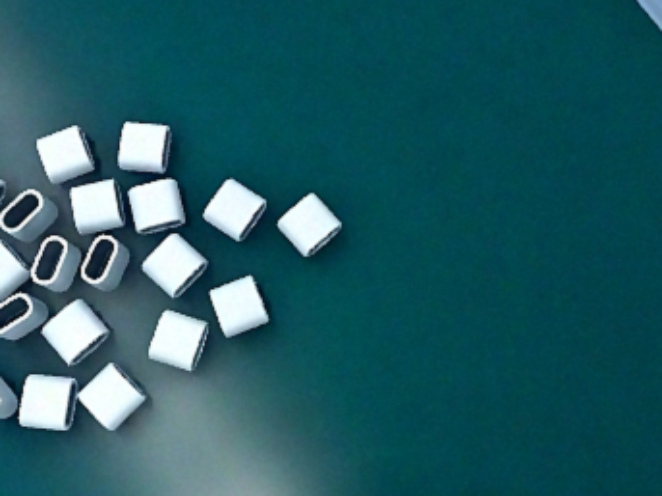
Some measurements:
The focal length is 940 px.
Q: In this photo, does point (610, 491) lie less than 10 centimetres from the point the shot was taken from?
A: no
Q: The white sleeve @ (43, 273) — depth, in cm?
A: approximately 20.4 centimetres
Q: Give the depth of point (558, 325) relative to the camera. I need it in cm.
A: approximately 20.1 centimetres
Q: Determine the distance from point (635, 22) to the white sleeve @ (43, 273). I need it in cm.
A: approximately 14.4 centimetres
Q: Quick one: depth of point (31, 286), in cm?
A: approximately 20.9 centimetres
